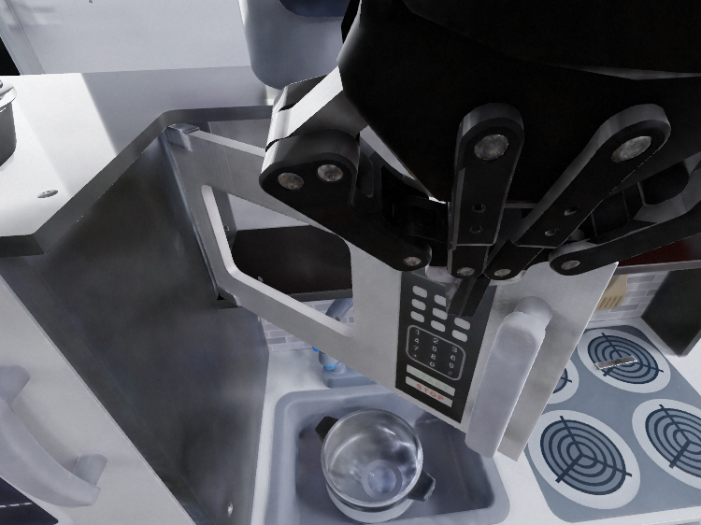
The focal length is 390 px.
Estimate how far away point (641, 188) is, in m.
0.11
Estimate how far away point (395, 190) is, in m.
0.12
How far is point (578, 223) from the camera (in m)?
0.09
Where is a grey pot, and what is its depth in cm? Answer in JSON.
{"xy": [349, 463], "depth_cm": 51.4}
